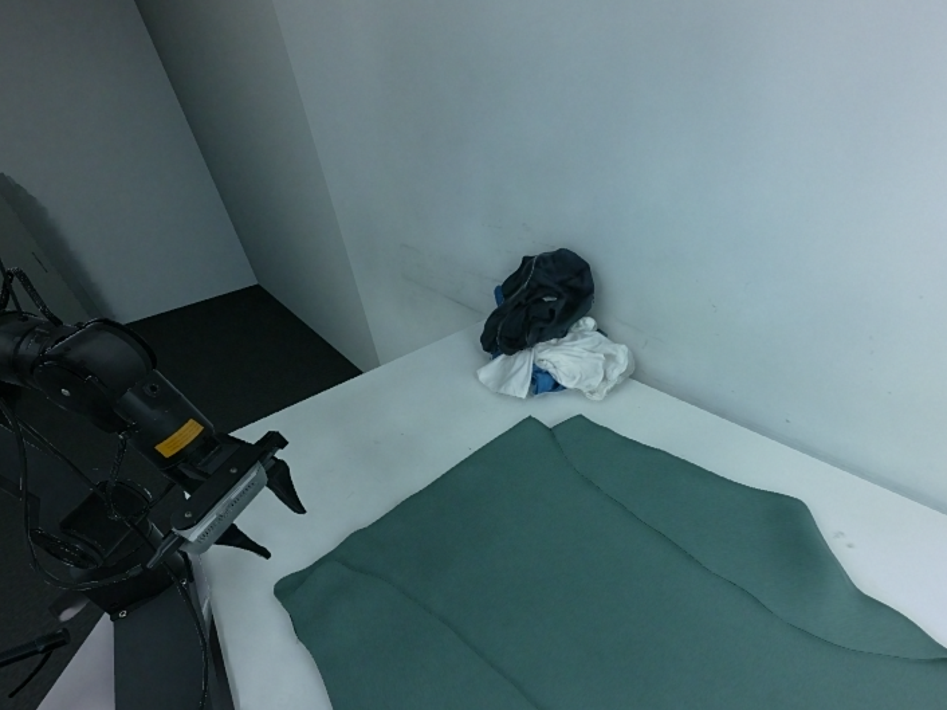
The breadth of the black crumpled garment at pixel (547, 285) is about 9.2 inches.
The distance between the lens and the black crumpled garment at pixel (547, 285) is 33.2 inches.
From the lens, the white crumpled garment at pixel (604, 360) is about 31.3 inches away.
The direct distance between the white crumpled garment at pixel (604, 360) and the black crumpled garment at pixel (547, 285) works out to 7.4 inches.
